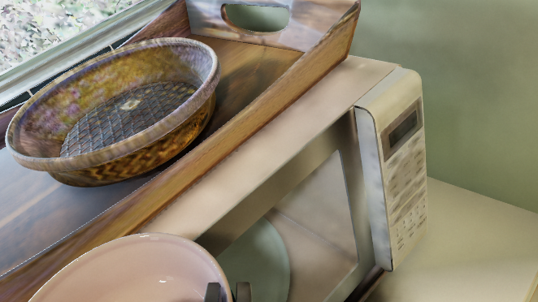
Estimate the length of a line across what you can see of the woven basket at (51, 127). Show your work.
Physical span ≈ 22.0 cm
Opposite edges: (20, 164), (220, 64)
Span in the image = √((220 − 20)² + (164 − 64)²) = 224 px
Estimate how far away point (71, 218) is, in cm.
39.1
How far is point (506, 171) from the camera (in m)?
0.60
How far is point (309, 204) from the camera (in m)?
0.57
